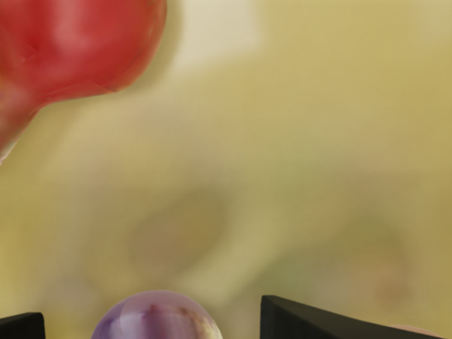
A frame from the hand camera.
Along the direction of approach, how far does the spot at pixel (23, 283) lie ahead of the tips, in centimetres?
Approx. 1.3 cm.

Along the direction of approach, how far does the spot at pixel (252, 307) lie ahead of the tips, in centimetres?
Approx. 1.1 cm.

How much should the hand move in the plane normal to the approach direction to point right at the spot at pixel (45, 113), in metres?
You'd move 0.020 m to the left and 0.042 m up.

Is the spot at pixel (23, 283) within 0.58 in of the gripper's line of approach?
No

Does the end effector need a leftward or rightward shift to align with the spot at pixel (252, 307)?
Easy: right.

